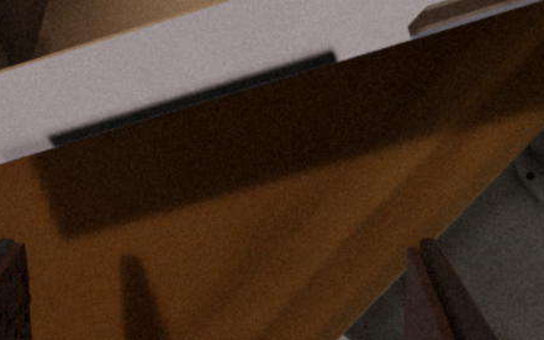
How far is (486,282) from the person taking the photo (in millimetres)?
682

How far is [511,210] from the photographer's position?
66.3 centimetres

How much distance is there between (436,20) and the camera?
5.98 inches

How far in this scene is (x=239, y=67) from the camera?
0.476 ft

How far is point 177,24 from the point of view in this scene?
0.14 meters
